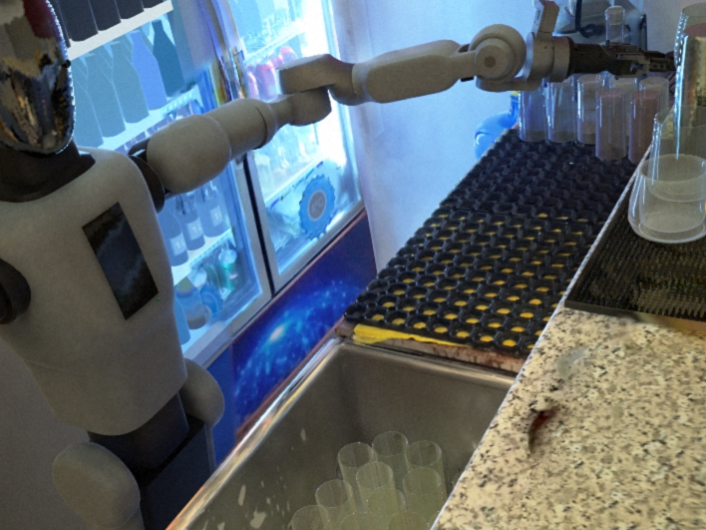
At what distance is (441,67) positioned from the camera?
1426 mm

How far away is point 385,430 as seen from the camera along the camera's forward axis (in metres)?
1.602

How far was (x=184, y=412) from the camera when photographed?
1.424 metres

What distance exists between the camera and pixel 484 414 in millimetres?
1454

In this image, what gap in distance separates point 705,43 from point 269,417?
83.6 centimetres

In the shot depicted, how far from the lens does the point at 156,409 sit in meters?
1.277

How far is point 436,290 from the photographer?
1.551 metres

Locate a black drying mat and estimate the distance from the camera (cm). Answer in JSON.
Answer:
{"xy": [520, 305], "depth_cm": 147.1}

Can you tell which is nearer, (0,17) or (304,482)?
(0,17)

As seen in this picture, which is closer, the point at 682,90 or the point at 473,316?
the point at 682,90

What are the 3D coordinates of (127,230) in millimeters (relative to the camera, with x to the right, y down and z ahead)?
(-303, -47, 1163)

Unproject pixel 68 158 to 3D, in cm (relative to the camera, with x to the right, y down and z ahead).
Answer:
(-37.2, -13.9, 112.7)

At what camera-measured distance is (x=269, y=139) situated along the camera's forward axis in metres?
1.472

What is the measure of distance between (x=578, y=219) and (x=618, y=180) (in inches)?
6.47

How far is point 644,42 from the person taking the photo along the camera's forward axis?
2063mm

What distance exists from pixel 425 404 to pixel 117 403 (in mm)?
544

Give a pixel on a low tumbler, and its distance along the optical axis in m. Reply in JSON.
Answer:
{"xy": [652, 200], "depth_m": 1.057}

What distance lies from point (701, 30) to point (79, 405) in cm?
99.9

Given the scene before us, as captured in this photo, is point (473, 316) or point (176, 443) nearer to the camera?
point (176, 443)
